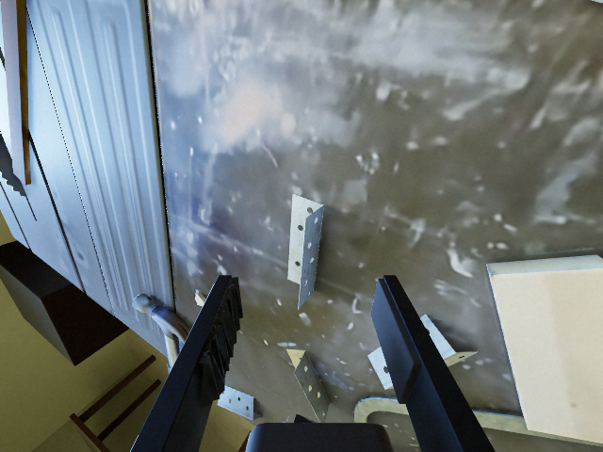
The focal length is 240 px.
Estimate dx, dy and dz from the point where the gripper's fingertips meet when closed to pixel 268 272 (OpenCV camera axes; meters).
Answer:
(-0.040, 0.014, 0.140)

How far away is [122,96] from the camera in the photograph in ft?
0.889

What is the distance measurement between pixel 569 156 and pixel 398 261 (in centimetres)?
11.3

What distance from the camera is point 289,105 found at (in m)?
0.188

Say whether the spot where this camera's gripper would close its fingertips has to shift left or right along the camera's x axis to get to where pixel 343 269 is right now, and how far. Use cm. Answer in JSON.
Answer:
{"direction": "right", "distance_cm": 3.6}

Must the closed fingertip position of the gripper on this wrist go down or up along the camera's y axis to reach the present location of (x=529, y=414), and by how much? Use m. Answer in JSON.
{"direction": "down", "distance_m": 0.099}

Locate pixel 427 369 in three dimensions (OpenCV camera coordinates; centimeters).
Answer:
(4.2, 4.8, 8.2)

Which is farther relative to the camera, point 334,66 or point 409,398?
point 334,66

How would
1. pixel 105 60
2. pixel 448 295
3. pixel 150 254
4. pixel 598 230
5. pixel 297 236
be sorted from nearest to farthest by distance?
pixel 598 230, pixel 448 295, pixel 297 236, pixel 105 60, pixel 150 254

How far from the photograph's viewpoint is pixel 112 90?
27.6 centimetres

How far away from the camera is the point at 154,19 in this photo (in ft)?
0.702

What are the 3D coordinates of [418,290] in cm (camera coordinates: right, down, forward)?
(9.5, 5.2, 19.7)

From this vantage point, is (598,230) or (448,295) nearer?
(598,230)

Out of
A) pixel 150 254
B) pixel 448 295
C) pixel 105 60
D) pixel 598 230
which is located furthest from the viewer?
pixel 150 254

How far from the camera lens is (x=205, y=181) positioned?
261mm

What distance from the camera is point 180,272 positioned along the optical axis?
35.7 centimetres

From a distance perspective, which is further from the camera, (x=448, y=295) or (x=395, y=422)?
(x=395, y=422)

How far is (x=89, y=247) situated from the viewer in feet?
1.563

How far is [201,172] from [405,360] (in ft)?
0.812

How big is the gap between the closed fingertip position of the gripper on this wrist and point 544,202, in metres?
0.148

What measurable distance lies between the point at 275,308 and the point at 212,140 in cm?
19.6

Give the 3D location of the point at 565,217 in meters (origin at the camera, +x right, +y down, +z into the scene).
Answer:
(0.151, -0.005, 0.139)

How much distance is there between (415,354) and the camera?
88 millimetres

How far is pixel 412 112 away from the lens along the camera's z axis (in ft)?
0.504

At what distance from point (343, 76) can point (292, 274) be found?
0.589 ft

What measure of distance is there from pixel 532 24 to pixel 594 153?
7.1 cm

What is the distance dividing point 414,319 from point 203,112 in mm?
237
